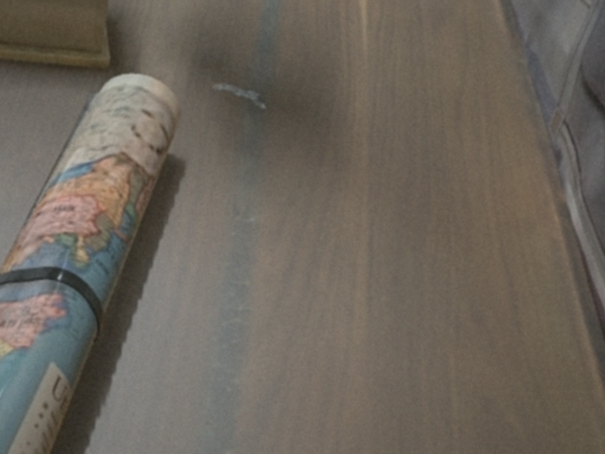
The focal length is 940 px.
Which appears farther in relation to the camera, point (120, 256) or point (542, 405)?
point (542, 405)

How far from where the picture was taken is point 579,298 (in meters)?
0.706

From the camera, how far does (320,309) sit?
0.630 metres

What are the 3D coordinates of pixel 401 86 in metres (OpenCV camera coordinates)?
(0.094, -0.134, 0.891)

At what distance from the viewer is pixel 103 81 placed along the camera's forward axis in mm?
776

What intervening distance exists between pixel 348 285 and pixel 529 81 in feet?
1.371

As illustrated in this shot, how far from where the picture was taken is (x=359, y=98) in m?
0.855

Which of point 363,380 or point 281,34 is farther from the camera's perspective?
point 281,34

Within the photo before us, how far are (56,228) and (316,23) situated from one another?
482 millimetres

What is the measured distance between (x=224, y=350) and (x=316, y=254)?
123mm

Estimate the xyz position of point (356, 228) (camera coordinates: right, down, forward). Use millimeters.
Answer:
(41, 2, 706)

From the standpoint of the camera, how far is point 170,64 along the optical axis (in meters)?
0.821

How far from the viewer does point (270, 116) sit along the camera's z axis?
796mm

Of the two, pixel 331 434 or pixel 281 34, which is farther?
pixel 281 34

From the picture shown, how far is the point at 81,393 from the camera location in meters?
0.531

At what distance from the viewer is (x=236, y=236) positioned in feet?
2.185

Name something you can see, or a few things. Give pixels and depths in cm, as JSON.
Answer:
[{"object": "rolled map", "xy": [8, 387], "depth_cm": 44.9}]
